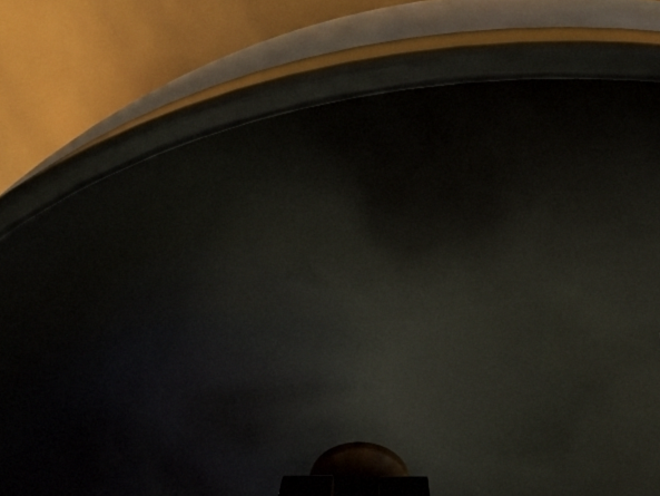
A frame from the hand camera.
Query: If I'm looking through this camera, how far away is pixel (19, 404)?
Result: 13.6 cm
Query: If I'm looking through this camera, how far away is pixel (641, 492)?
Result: 16.9 cm
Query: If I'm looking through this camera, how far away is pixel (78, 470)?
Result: 15.4 cm
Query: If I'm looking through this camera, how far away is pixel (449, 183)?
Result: 14.2 cm
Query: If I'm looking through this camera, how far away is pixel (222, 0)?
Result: 14.4 cm
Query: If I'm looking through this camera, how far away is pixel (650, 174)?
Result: 13.3 cm
